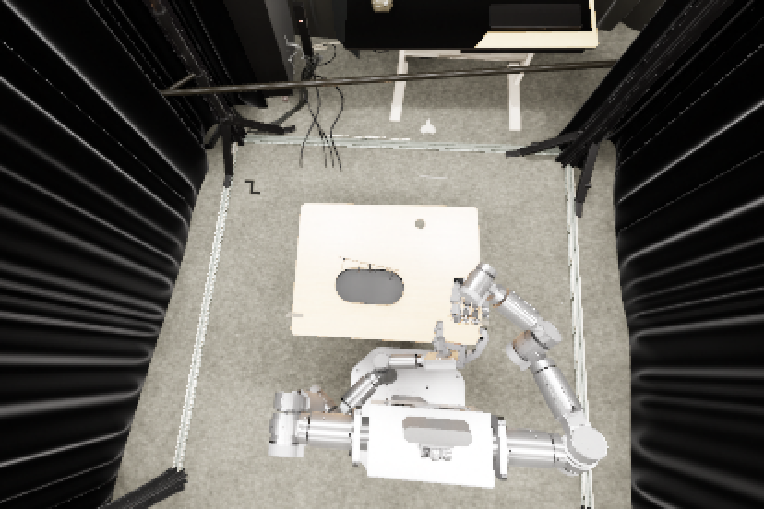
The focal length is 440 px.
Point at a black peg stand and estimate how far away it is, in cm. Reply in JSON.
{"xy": [373, 284], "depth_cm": 191.9}
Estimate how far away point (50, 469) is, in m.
1.81
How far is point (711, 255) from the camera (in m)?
1.71
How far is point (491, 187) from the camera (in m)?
2.68
